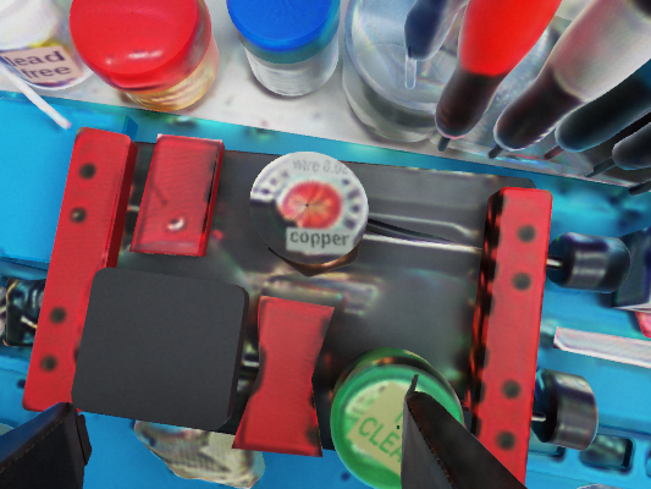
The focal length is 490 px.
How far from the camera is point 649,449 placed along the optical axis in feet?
0.458

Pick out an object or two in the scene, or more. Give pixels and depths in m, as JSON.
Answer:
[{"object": "copper wire spool", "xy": [294, 198], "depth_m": 0.118}, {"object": "blue-lidded jar", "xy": [293, 78], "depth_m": 0.149}]

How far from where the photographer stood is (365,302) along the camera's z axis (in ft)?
0.450

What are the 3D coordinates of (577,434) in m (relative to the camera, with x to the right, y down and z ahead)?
(0.063, 0.047, 0.125)

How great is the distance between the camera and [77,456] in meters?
0.081

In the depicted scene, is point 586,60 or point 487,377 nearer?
point 586,60

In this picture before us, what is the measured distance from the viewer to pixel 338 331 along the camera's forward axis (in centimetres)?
13.7

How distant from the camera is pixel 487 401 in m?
0.123

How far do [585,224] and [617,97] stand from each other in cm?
5.6

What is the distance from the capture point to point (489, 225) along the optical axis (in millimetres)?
133

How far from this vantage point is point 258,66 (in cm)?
14.9

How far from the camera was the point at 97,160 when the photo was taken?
5.37 inches

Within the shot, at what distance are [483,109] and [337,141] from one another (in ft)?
0.175

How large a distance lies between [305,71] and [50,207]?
8.8 cm

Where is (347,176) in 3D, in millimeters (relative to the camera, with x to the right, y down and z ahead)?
(5, -16, 118)

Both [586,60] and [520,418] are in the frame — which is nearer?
[586,60]

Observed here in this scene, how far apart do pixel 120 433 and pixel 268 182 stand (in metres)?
0.090

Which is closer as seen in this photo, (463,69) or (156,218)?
(463,69)
